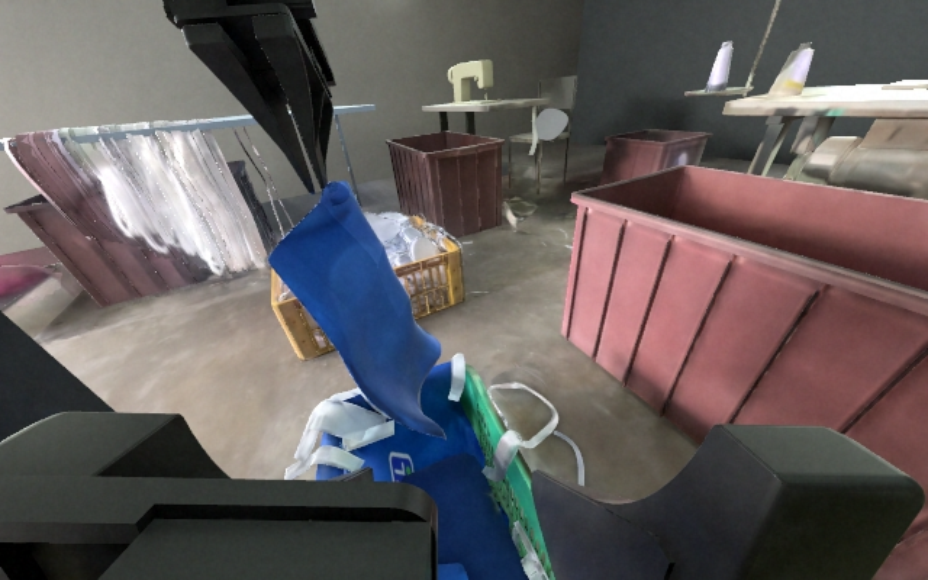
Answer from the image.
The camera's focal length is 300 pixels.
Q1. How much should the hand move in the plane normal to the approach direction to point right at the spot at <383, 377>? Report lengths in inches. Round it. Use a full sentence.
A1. The in-plane displacement from the gripper axis to the spot at <383, 377> amounts to 3 inches left and 3 inches down.

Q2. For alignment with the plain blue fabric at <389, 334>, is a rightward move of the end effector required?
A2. No.

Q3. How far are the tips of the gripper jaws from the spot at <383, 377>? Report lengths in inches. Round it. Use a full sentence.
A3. The spot at <383, 377> sits 8 inches from the gripper's fingertips.

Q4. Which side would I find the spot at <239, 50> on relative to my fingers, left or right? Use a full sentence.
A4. Horizontally, the spot at <239, 50> is offset from the gripper to the left.

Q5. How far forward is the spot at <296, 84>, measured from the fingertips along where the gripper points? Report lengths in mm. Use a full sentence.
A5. The approach-axis offset between the TCP and the spot at <296, 84> is 138 millimetres.

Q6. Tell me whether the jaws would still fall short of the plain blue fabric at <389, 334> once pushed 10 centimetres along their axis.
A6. Yes.

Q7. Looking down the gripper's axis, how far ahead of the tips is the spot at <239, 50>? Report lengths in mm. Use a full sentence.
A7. Looking down the gripper's axis, the fingertips are behind the spot at <239, 50> by 132 millimetres.

